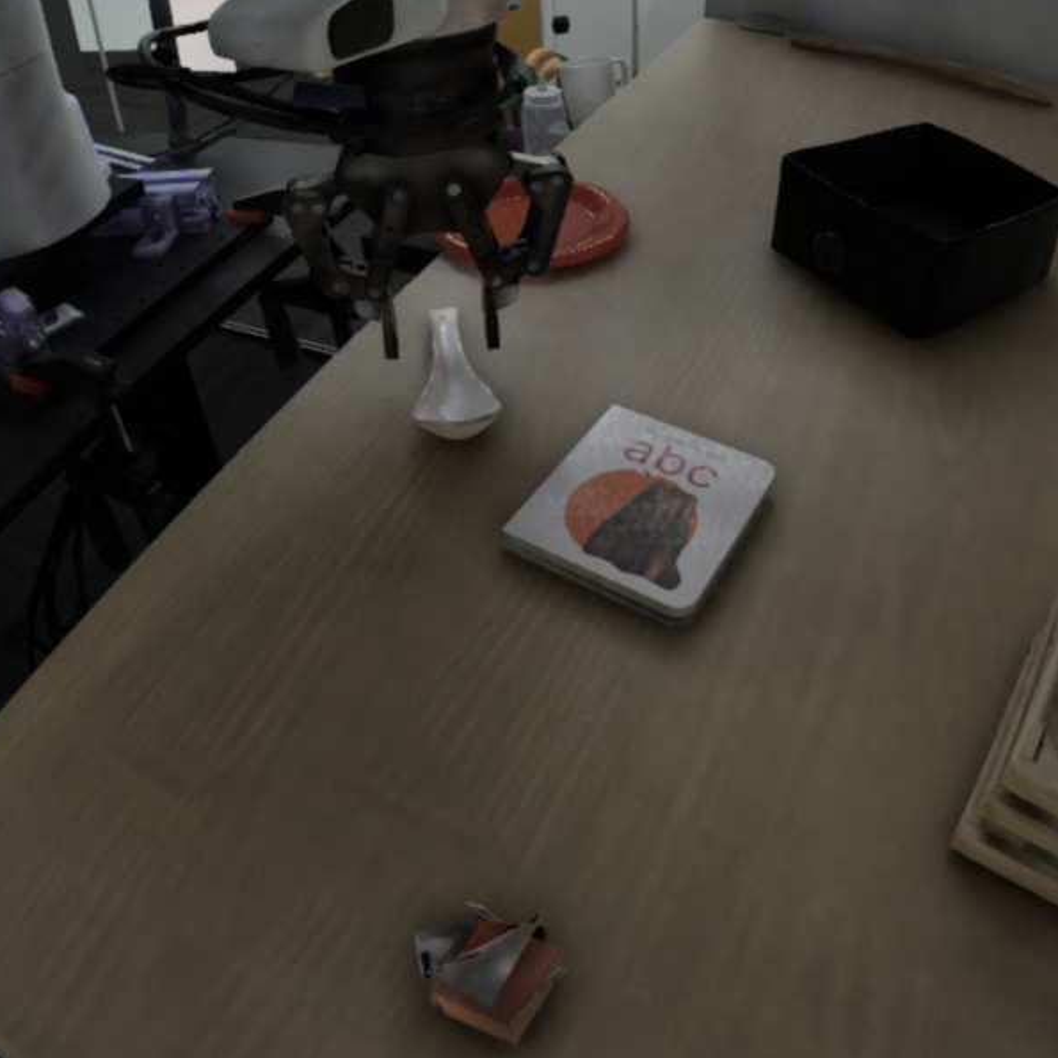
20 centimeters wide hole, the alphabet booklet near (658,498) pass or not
yep
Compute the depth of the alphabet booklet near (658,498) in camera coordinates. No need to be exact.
Somewhere near 40 centimeters.
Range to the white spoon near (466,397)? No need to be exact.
Roughly 48 centimeters.
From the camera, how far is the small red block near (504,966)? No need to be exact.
About 24 centimeters.
